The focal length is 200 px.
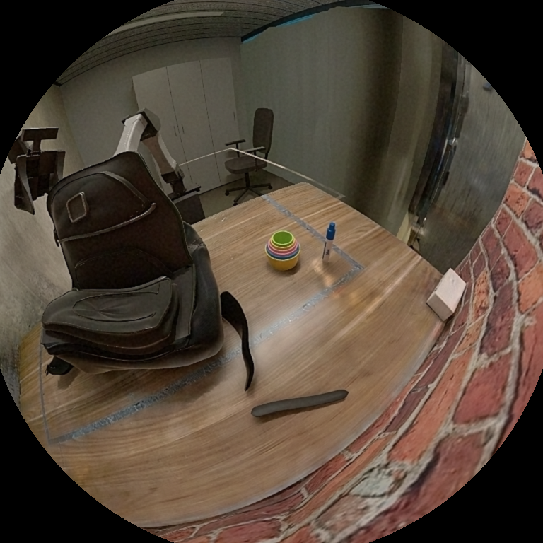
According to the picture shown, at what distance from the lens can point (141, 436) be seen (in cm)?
23.1

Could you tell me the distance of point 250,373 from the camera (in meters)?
0.299

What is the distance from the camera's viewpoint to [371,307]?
0.401 metres

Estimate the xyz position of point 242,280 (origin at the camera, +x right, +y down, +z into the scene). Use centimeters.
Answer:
(-7.0, 2.1, 47.0)

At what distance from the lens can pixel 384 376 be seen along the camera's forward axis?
301 mm

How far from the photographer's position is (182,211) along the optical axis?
0.806 meters

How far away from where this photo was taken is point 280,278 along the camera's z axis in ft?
1.537

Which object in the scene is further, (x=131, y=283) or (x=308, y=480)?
(x=131, y=283)

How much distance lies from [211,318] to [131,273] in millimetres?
176

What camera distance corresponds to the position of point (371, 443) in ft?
0.614

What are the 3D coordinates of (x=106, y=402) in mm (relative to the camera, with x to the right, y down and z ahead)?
(-369, 293, 263)

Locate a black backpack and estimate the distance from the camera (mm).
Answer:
(141, 270), 302 mm

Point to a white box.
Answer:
(440,298)

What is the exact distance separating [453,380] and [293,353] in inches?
10.96

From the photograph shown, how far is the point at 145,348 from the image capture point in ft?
0.772

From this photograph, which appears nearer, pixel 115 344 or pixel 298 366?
pixel 115 344

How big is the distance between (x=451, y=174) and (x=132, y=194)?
6.002ft

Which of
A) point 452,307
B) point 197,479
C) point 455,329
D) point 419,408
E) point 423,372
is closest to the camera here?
point 419,408

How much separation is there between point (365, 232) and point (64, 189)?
0.756 meters
